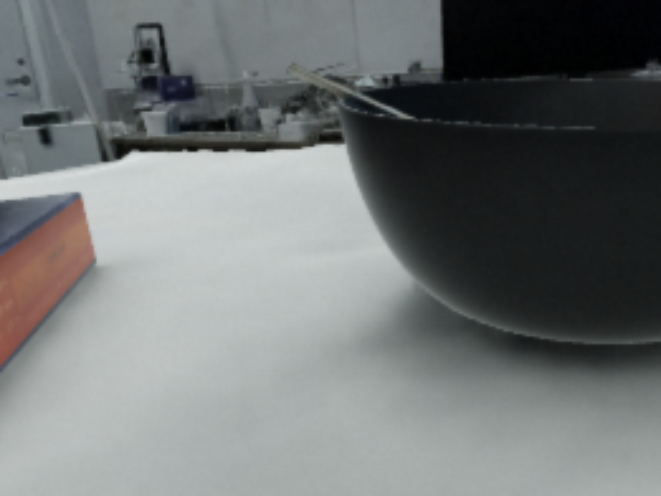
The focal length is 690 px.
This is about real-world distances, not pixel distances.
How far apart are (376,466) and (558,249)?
0.066m

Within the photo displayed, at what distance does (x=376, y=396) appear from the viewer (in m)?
0.182

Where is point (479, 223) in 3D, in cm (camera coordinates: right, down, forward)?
(3.8, -0.5, 16.8)

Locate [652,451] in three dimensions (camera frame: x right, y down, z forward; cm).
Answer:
(7.0, 4.5, 14.0)

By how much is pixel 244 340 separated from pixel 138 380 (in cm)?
3.7

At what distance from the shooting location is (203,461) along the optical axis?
0.161 m

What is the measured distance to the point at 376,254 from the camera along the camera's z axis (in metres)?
0.304

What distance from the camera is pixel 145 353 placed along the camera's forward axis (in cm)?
23.1

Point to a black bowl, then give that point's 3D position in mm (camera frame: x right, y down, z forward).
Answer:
(591,201), at (59, -10, 150)

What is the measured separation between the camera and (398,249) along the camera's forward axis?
0.675 ft

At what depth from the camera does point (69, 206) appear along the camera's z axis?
1.056 ft

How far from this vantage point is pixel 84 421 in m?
0.189

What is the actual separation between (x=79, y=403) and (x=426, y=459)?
0.341 feet

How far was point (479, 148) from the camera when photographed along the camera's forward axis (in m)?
0.159
